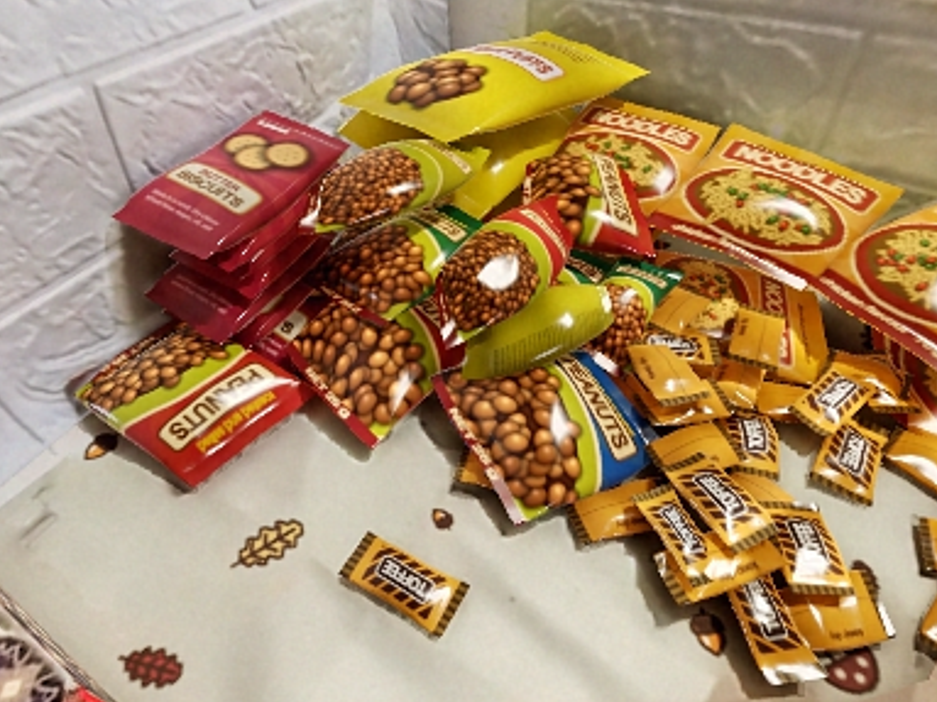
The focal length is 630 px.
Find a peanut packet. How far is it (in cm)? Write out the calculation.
Location: (201, 387)
Edge pixels: (149, 454), (234, 342)
Apparent span = √((234 - 149)² + (454 - 342)²) = 141 px
True span ≈ 7.5 cm
Distance = focal length · true span / apparent span = 630 · 7.5 / 141 = 33.5 cm
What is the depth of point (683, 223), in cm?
38.1
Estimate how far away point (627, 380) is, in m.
0.36
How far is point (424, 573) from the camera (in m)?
0.29
